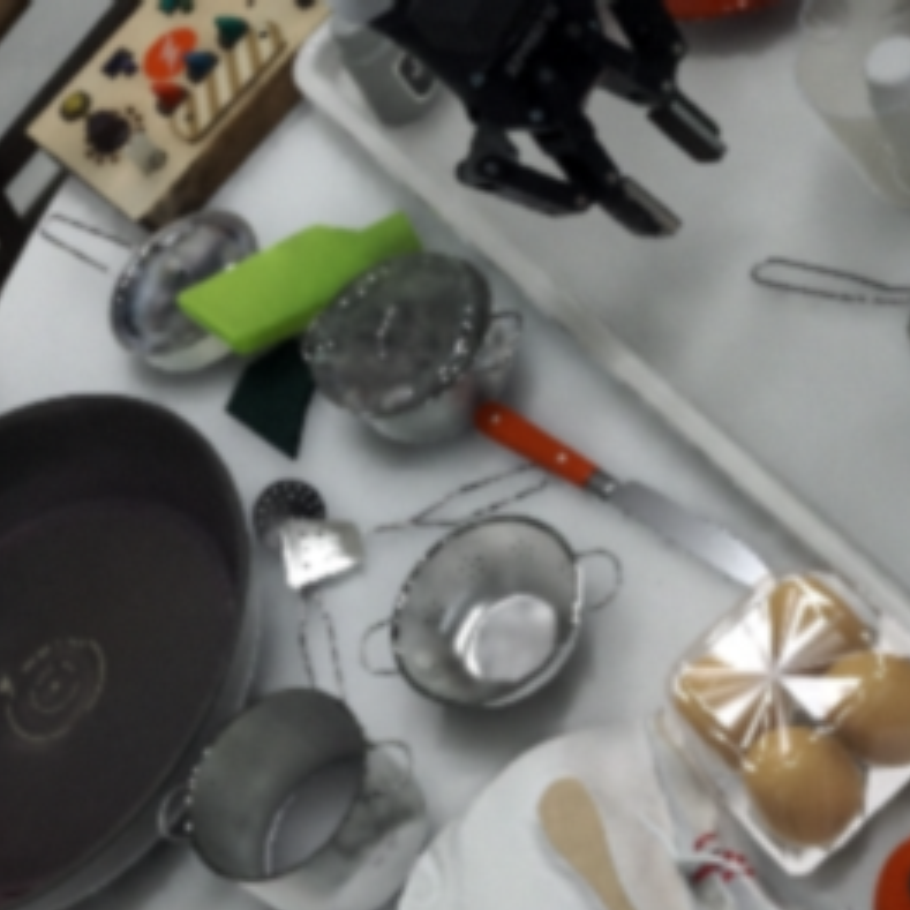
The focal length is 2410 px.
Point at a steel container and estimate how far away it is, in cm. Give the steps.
Pixel: (306, 787)
Edge pixels: (249, 892), (363, 726)
Apparent size = sqrt((363 - 249)**2 + (892 - 726)**2) = 201 px
Actual size ~ 9.1 cm
Distance from the camera = focal length * actual size / apparent size = 2410 * 9.1 / 201 = 109.1 cm
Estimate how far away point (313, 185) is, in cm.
139.3
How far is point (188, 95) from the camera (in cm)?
144.6
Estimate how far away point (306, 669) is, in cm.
120.6
